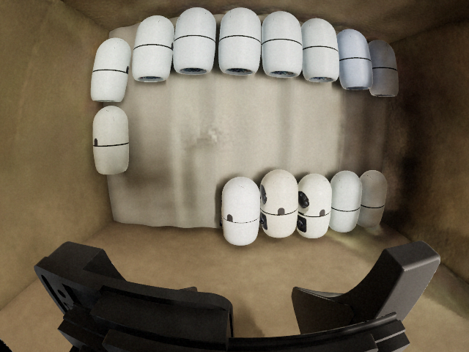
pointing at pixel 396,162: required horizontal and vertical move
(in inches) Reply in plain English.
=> Getting the TCP in line with pixel 396,162 takes 13.2 inches right and 2.0 inches up.
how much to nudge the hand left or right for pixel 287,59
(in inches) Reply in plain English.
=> Lining my fingers up with pixel 287,59 takes a sideways move of 2.4 inches right.
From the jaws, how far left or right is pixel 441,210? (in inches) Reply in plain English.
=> For the fingers to line up with pixel 441,210, the hand should shift 13.8 inches right.
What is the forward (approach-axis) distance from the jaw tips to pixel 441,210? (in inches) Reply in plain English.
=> The gripper's remaining advance to be level with pixel 441,210 is 4.2 inches.
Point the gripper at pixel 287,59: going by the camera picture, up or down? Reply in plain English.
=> To point right at pixel 287,59, the image-frame shift for the gripper is up.
